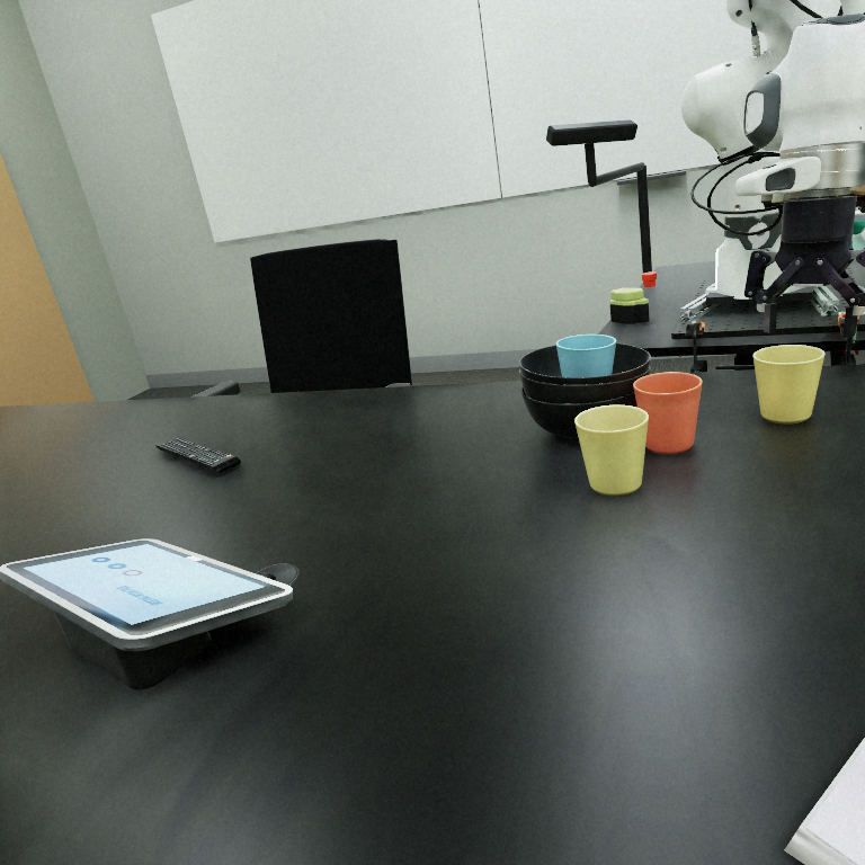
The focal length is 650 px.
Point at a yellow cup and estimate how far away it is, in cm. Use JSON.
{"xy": [787, 373], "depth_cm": 77.5}
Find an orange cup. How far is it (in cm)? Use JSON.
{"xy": [679, 397], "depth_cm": 74.4}
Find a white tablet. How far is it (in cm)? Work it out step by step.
Location: (136, 587)
Edge pixels: (62, 628), (290, 586)
Span in pixels = sqrt((290 - 62)^2 + (628 - 586)^2) = 232 px
Actual span: about 21.5 cm
Distance from the camera = focal length * actual span / span in pixels = 650 * 21.5 / 232 = 60.2 cm
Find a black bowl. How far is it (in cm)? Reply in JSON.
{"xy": [547, 365], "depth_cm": 94.3}
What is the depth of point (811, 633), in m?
0.485
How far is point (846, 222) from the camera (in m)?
0.738
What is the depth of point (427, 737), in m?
0.455
